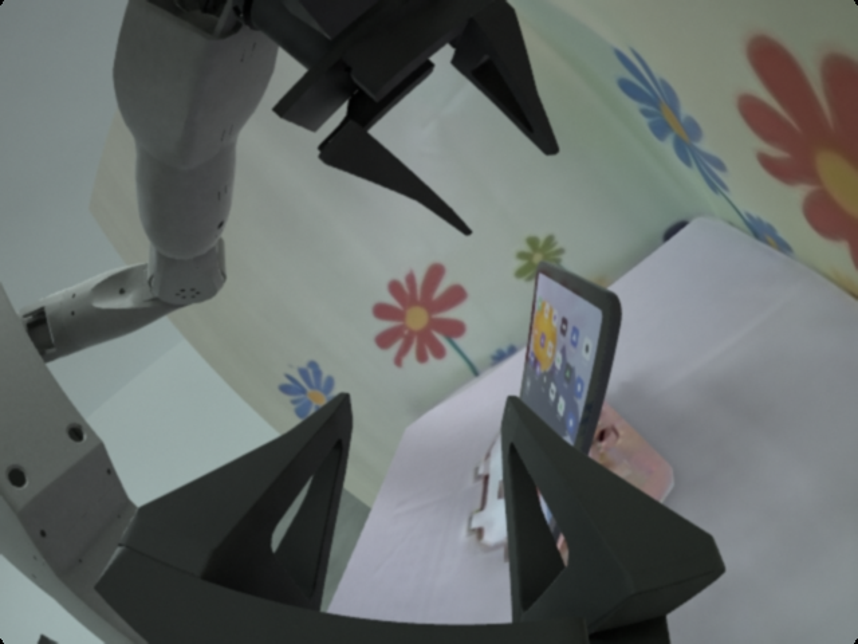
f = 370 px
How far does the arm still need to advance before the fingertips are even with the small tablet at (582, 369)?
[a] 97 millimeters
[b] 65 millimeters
[b] 65 millimeters
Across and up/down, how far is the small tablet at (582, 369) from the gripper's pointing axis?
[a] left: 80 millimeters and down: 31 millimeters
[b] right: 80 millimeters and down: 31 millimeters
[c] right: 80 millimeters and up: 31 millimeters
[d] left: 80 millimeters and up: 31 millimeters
[b] right: 80 millimeters and down: 31 millimeters
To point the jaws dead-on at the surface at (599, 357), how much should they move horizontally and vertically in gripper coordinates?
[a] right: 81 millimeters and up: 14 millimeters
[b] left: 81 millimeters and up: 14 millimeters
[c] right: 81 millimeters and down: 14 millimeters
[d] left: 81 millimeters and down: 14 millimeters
[c] right: 81 millimeters and down: 14 millimeters
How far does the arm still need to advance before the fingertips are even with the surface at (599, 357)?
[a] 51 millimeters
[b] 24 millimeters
[a] 51 millimeters
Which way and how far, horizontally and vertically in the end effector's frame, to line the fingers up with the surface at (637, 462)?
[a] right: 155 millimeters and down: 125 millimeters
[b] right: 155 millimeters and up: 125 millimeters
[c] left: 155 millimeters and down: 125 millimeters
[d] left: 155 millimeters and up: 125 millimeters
[a] right: 155 millimeters and down: 125 millimeters
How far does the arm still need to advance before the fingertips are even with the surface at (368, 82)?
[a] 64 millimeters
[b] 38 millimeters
[a] 64 millimeters
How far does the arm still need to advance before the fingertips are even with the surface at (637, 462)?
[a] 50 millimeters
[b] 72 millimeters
[b] 72 millimeters
